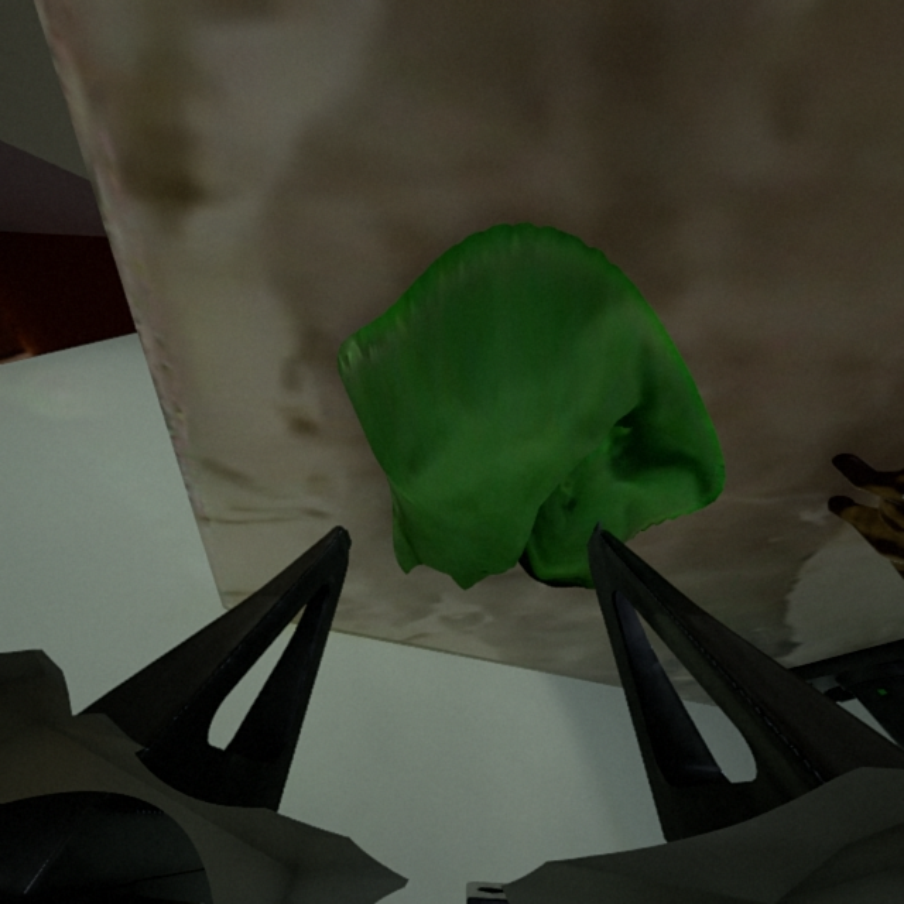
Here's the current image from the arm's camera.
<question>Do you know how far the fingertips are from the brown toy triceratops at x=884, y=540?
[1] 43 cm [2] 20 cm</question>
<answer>[2]</answer>
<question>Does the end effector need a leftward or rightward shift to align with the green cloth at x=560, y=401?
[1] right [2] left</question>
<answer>[1]</answer>
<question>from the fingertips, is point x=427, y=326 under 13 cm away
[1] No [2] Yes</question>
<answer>[2]</answer>
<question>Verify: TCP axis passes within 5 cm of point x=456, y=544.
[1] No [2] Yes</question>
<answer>[2]</answer>
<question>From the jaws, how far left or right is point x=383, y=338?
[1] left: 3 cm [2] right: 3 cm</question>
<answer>[1]</answer>
